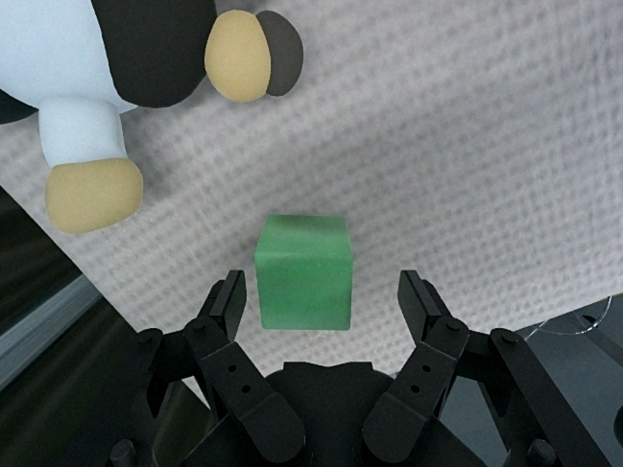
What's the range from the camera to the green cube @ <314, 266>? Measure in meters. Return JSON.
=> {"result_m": 0.158}
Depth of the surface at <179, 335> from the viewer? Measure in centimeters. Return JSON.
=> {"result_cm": 12.0}
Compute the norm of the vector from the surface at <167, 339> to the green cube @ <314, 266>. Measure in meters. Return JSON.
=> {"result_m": 0.075}
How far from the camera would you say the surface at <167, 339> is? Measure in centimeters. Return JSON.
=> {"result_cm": 11.8}
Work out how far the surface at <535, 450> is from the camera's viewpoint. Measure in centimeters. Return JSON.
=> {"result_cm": 7.9}
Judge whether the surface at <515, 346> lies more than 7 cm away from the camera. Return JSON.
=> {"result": true}
